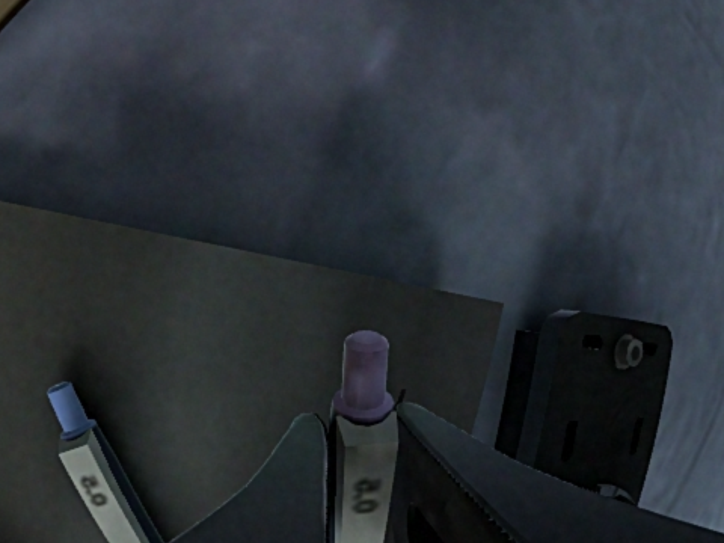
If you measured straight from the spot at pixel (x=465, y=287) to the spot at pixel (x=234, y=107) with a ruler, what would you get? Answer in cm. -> 10.0 cm.
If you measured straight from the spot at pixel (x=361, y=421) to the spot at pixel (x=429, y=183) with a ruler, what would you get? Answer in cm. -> 11.6 cm.
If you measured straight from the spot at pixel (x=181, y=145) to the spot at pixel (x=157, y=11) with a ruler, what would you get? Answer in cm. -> 5.0 cm.
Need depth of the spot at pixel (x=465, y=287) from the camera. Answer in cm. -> 17.0 cm.
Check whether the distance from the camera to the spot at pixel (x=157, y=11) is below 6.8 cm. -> No.
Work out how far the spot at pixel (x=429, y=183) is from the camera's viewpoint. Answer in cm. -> 16.6 cm.
